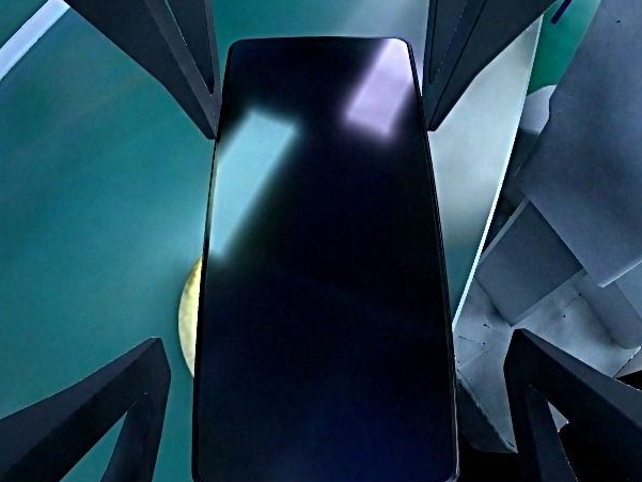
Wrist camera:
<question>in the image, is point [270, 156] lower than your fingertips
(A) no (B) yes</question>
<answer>(A) no</answer>
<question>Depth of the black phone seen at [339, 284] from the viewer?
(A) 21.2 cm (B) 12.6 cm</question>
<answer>(B) 12.6 cm</answer>
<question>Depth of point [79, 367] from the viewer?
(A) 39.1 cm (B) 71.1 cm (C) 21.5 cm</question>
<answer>(C) 21.5 cm</answer>
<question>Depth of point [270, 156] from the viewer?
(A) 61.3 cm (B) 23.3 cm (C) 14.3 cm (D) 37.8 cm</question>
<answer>(C) 14.3 cm</answer>
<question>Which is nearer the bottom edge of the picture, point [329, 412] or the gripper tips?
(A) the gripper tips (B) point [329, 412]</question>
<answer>(B) point [329, 412]</answer>
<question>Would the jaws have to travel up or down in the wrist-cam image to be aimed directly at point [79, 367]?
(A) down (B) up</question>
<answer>(A) down</answer>
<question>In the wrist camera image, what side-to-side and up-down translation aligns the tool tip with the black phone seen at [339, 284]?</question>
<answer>0.0 cm right / 0.8 cm up</answer>
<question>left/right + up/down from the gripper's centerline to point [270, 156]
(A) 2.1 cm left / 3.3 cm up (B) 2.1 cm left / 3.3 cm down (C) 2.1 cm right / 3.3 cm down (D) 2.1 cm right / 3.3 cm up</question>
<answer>(A) 2.1 cm left / 3.3 cm up</answer>
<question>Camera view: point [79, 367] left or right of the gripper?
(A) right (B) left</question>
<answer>(B) left</answer>
